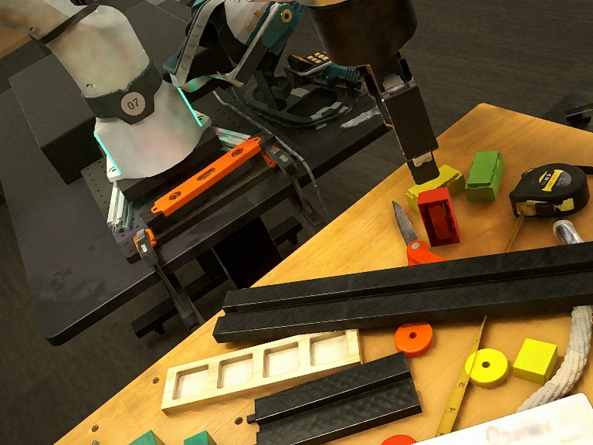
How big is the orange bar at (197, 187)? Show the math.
True size ≈ 22.6 cm
Opposite edges: (146, 224), (273, 135)
Size in the image = √((273 - 146)² + (224 - 135)²) = 155 px
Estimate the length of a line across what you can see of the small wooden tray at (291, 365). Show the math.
True size ≈ 21.4 cm
Opposite edges: (163, 393), (360, 344)
Size in the image = √((360 - 163)² + (393 - 344)²) = 203 px
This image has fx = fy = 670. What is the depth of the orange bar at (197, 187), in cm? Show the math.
Depth = focal length · true size / size in the image = 670 · 22.6 / 155 = 97.7 cm
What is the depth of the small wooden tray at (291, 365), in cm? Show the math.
Depth = focal length · true size / size in the image = 670 · 21.4 / 203 = 70.6 cm
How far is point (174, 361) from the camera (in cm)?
74.8
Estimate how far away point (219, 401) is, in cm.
67.5
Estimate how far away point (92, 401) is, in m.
2.043
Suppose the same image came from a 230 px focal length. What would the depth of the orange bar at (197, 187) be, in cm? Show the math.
Depth = focal length · true size / size in the image = 230 · 22.6 / 155 = 33.5 cm
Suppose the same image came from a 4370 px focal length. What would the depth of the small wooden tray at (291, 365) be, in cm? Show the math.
Depth = focal length · true size / size in the image = 4370 · 21.4 / 203 = 460.7 cm
